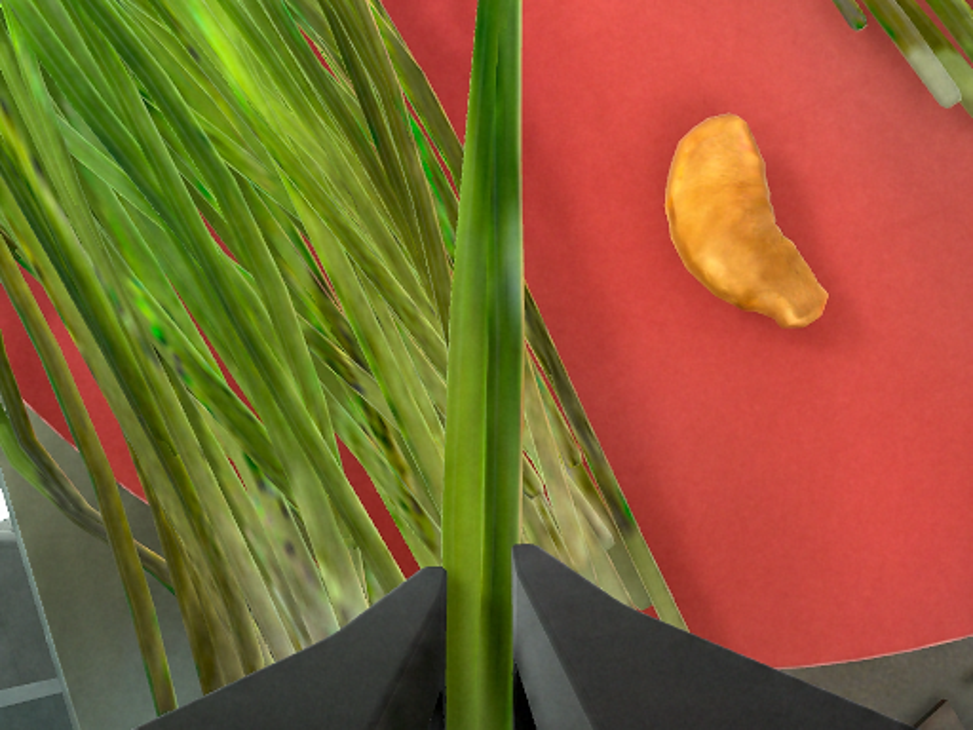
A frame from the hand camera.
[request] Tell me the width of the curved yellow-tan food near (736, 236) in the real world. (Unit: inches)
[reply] I'd say 0.8 inches.
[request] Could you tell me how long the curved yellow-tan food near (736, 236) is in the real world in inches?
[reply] Looks like 1.7 inches.
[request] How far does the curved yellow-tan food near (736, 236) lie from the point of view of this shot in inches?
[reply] Maybe 7.4 inches.
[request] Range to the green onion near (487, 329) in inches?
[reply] The camera is 4.3 inches from the green onion near (487, 329).
